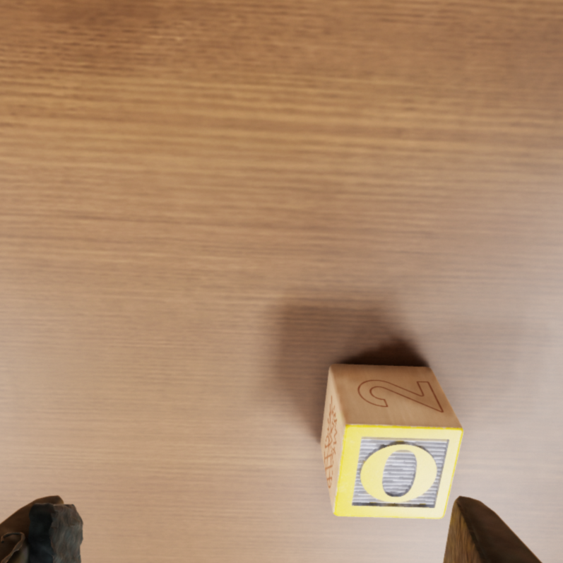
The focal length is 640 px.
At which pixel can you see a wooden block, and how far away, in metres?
[373, 423], 0.159 metres

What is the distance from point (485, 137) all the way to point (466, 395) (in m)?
0.076

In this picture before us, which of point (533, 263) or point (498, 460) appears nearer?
point (533, 263)

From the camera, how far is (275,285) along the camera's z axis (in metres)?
0.176

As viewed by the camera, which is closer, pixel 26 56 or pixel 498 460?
pixel 26 56

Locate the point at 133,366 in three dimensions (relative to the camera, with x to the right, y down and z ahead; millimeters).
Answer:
(-43, 25, 183)

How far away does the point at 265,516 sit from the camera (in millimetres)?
207

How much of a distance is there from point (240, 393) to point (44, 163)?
0.084 meters

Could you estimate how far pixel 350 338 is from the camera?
18.3 centimetres

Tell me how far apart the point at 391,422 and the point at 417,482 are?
20 mm

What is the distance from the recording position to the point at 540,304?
0.598 feet

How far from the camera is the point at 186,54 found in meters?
0.152

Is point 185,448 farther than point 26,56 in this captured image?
Yes

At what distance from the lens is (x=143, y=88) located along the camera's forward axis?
154 mm

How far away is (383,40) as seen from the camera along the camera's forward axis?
0.503 ft

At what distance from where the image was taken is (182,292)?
17.5 centimetres

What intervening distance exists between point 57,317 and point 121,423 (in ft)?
0.126

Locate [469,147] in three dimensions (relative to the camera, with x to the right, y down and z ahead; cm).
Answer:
(4.7, -3.3, 16.4)
